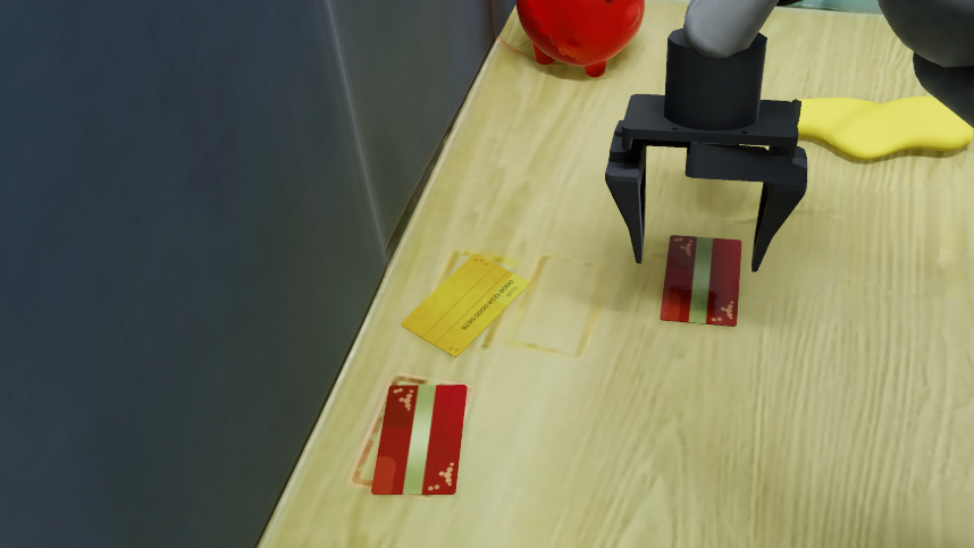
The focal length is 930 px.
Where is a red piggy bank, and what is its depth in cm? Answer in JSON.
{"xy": [557, 8], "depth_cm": 78.7}
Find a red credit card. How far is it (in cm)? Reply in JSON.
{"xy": [694, 274], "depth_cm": 69.1}
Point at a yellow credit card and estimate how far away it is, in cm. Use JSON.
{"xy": [454, 304], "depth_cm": 68.6}
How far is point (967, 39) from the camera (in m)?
0.287
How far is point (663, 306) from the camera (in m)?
0.673
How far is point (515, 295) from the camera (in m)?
0.688
